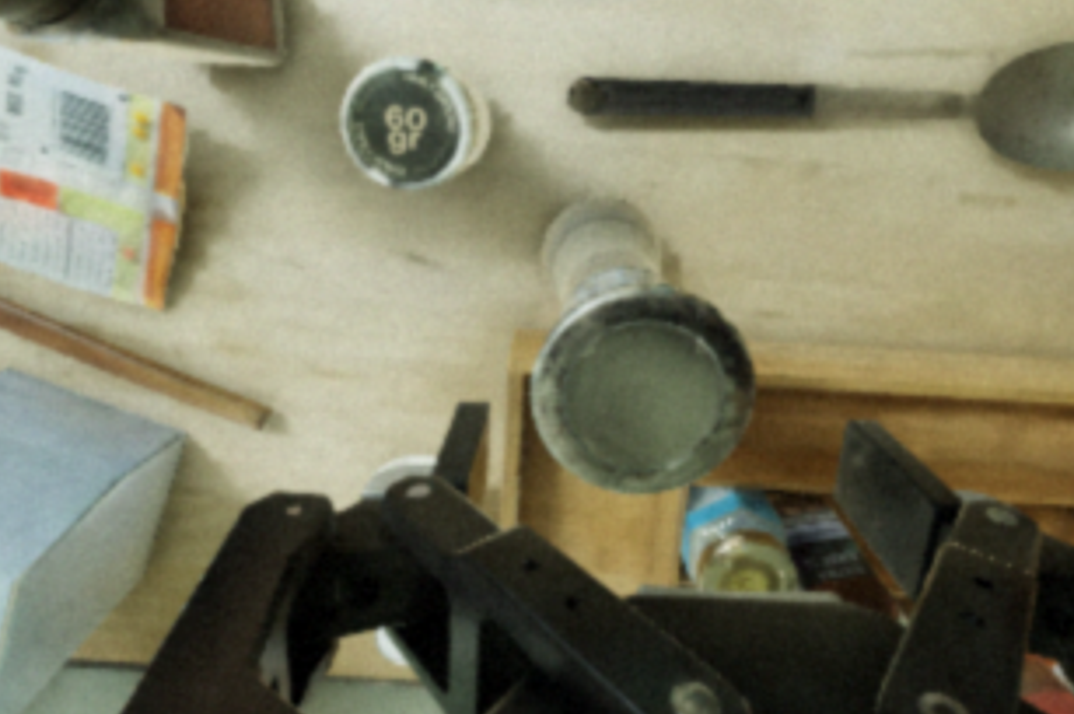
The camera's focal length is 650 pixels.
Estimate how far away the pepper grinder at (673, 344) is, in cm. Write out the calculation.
Physical size ≈ 5.6 cm
Edge pixels: (542, 344), (744, 344)
Apparent size = 744 - 542 = 202 px
Depth = focal length · physical size / apparent size = 650 · 5.6 / 202 = 18.0 cm
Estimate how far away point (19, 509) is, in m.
0.298
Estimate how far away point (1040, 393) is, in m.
0.334
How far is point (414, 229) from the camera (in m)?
0.363
